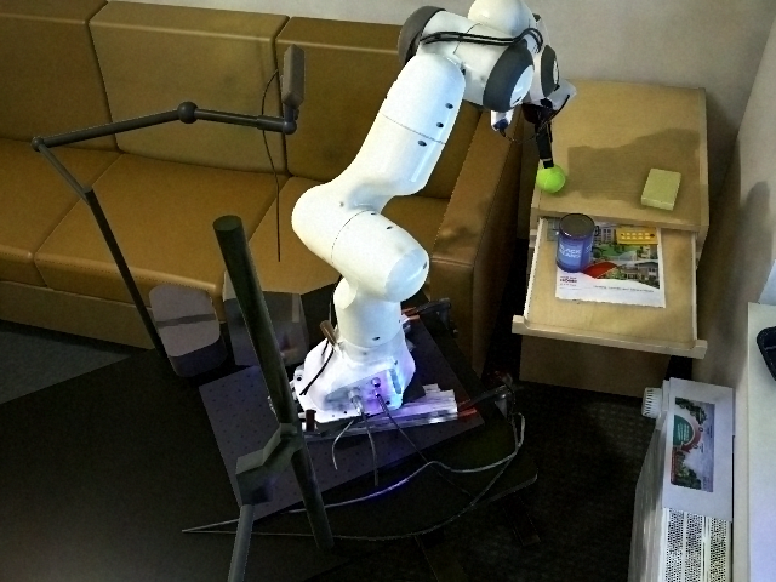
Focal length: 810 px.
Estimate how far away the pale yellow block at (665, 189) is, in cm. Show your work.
Physical span ~ 7.3 cm
Edge pixels: (645, 184), (677, 192)
Apparent span = sqrt((677 - 645)**2 + (192 - 184)**2) = 33 px
Depth = focal length * physical span / apparent span = 810 * 7.3 / 33 = 179.2 cm
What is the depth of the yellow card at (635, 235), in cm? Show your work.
Physical span ~ 9.0 cm
Edge pixels: (615, 235), (656, 235)
Apparent span = 656 - 615 = 41 px
Depth = focal length * physical span / apparent span = 810 * 9.0 / 41 = 177.8 cm
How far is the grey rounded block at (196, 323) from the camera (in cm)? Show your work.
Physical span ~ 11.3 cm
Edge pixels: (160, 336), (216, 317)
Apparent span = sqrt((216 - 160)**2 + (336 - 317)**2) = 59 px
Depth = focal length * physical span / apparent span = 810 * 11.3 / 59 = 155.1 cm
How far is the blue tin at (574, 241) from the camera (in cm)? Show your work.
Physical span ~ 13.0 cm
Edge pixels: (571, 272), (578, 213)
Apparent span = sqrt((578 - 571)**2 + (272 - 213)**2) = 59 px
Depth = focal length * physical span / apparent span = 810 * 13.0 / 59 = 178.5 cm
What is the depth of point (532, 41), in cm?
131.7
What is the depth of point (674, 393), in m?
1.653
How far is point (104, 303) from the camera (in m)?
2.375
